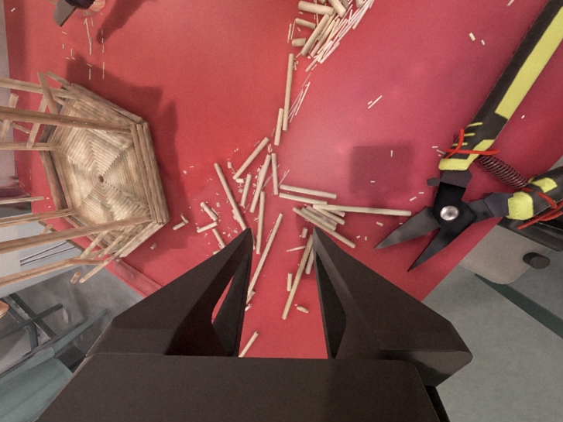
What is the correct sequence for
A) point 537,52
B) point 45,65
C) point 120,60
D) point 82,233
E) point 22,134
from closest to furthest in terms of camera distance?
point 537,52 → point 82,233 → point 120,60 → point 45,65 → point 22,134

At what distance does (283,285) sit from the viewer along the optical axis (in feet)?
0.743

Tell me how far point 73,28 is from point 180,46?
16.5 centimetres

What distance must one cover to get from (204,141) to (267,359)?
22.2 centimetres

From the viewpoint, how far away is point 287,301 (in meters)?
0.225

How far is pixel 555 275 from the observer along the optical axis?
0.711m

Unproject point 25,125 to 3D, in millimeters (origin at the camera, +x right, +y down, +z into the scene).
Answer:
(-414, -139, 306)

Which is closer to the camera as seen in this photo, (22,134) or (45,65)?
(45,65)

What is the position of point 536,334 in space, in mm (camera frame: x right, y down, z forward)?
(1008, 490, 772)

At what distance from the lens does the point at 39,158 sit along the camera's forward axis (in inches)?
12.45

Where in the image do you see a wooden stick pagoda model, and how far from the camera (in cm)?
[114, 177], 25.9 cm

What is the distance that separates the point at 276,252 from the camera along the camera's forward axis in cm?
21.9

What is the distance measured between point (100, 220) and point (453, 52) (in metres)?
0.444

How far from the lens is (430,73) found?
5.65 inches

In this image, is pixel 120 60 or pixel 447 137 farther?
pixel 120 60

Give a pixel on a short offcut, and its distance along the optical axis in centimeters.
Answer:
(341, 8), 14.6 centimeters

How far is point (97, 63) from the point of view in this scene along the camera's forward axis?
23.3 centimetres

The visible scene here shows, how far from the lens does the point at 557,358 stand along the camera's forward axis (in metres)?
0.770

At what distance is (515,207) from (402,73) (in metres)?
0.125
